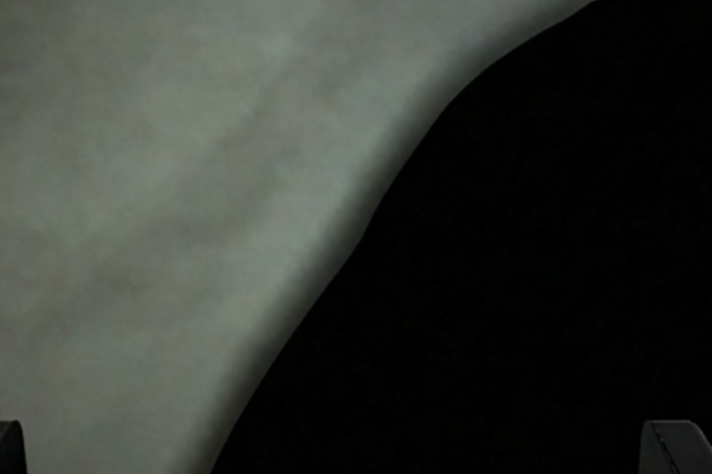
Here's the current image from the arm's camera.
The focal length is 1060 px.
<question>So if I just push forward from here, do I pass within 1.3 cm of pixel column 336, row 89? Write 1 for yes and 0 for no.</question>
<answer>0</answer>
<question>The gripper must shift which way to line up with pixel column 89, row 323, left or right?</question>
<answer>The lateral correction needed for pixel column 89, row 323 is to the left.</answer>
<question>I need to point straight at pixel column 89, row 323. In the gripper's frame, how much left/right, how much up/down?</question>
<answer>To center pixel column 89, row 323 on the tool axis, the gripper moves 8.2 cm left and 4.6 cm down.</answer>
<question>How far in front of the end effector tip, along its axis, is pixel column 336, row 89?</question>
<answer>The forward offset of pixel column 336, row 89 from the gripper's fingertips along the gripper's axis is 17.3 cm.</answer>
